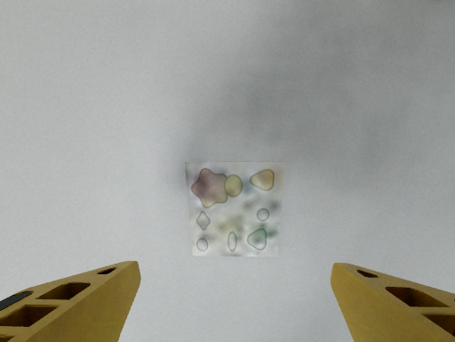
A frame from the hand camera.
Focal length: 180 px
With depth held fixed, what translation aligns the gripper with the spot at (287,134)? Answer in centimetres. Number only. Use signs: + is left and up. -3.6, 5.9
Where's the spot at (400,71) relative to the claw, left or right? right
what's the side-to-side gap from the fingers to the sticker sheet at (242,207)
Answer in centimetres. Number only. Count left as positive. -0.7
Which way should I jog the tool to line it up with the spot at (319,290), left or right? right
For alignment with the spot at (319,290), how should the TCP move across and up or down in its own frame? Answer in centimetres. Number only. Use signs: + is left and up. -7.7, -7.5
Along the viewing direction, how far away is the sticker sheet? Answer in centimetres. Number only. 13.3
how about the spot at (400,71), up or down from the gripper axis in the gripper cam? up
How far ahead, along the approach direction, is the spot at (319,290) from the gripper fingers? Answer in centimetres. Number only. 5.2
